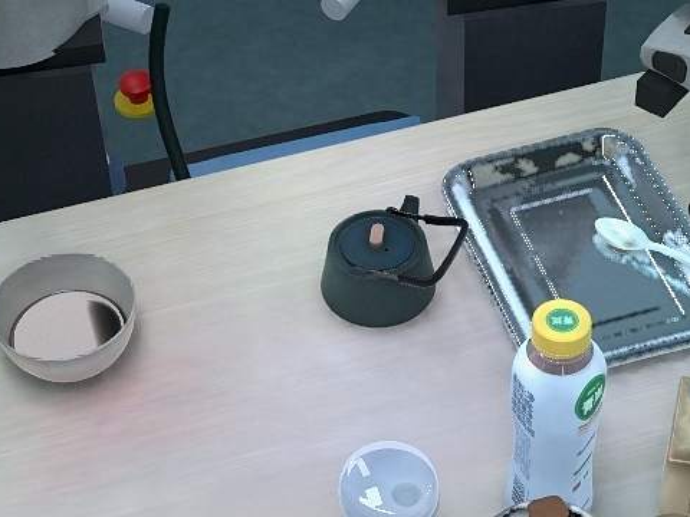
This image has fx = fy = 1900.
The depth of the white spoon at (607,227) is 1.62 metres.
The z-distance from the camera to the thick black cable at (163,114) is 1.84 metres.
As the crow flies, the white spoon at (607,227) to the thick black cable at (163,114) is 0.47 metres.
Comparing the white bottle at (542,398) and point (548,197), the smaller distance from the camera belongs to the white bottle at (542,398).
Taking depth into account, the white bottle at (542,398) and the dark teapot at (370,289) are 0.27 metres apart.
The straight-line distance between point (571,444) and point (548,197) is 0.38 metres.
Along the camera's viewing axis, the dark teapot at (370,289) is 1.53 metres out.
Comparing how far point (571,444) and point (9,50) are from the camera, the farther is point (9,50).
